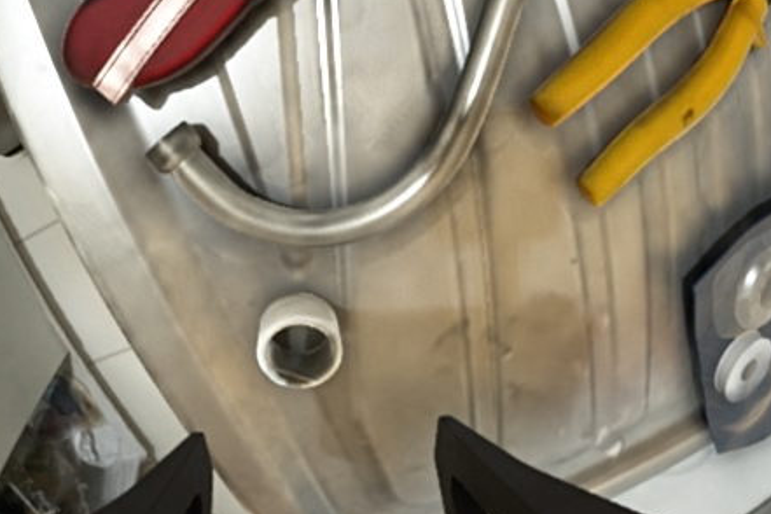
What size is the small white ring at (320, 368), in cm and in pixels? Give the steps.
Actual size ≈ 3.5 cm
Edge pixels: (298, 291), (298, 388)
Size in pixels = 388 − 291 = 97 px
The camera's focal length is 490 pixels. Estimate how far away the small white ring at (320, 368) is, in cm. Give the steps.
Distance from the camera = focal length × actual size ÷ size in pixels = 490 × 3.5 ÷ 97 = 17.7 cm
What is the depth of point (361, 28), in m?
0.144
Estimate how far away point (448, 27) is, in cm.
14.7
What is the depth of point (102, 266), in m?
0.163
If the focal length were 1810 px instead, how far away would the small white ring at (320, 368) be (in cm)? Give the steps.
Distance from the camera = focal length × actual size ÷ size in pixels = 1810 × 3.5 ÷ 97 = 65.3 cm
